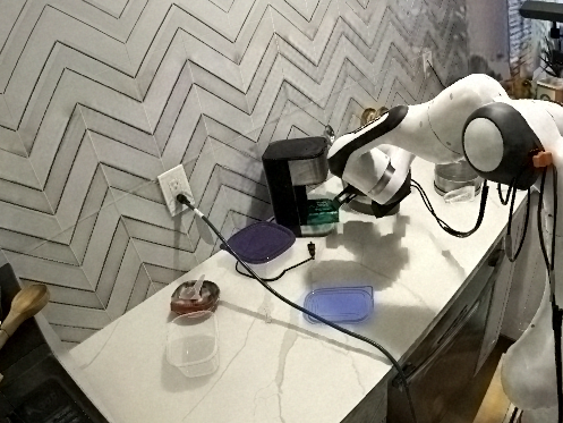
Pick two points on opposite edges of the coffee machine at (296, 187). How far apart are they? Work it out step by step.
Actual size ≈ 28.5 cm
Edges: (293, 138), (301, 238)
Apparent size = √((301 − 293)² + (238 − 138)²) = 100 px
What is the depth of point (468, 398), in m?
1.552
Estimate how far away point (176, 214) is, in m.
1.080
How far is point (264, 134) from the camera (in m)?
1.199
